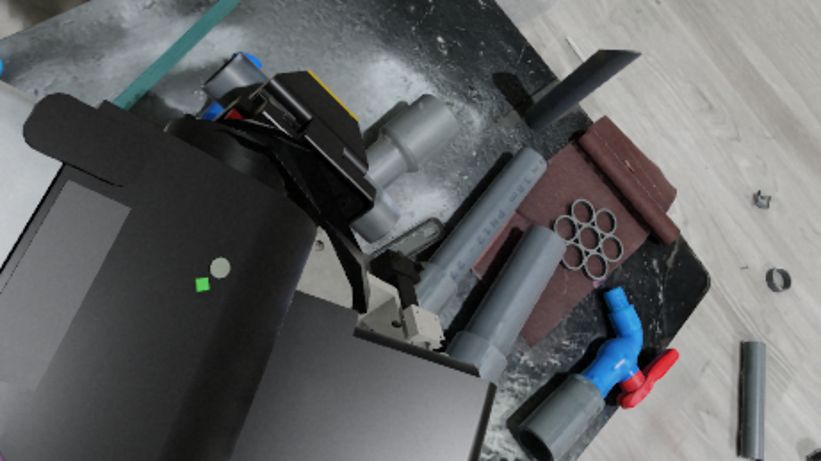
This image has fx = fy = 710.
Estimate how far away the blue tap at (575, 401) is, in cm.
52.8
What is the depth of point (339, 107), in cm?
34.3
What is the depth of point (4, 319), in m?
0.117
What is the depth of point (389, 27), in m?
0.569
